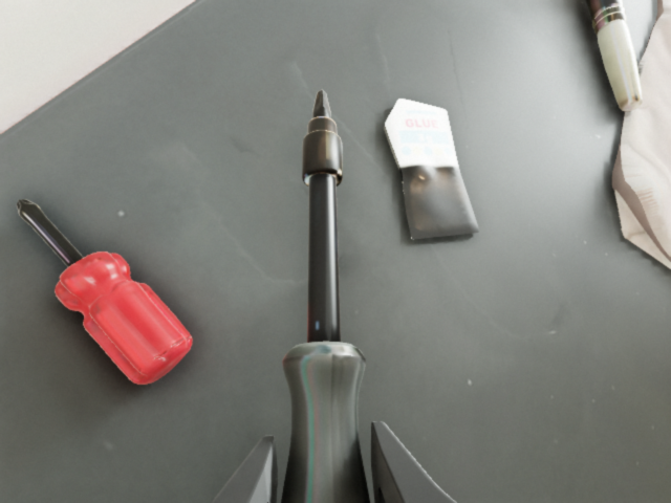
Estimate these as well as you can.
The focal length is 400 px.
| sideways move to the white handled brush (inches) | 7.3 to the right |
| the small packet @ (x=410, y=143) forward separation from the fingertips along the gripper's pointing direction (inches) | 5.0 |
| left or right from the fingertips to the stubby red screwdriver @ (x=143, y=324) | left |
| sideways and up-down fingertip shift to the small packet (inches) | 1.8 to the right; 2.7 up |
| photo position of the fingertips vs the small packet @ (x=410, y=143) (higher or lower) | lower |
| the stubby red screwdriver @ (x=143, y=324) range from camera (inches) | 5.4 |
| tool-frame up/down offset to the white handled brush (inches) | 4.2 up |
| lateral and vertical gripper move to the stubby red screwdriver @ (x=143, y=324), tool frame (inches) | 2.4 to the left; 0.6 up |
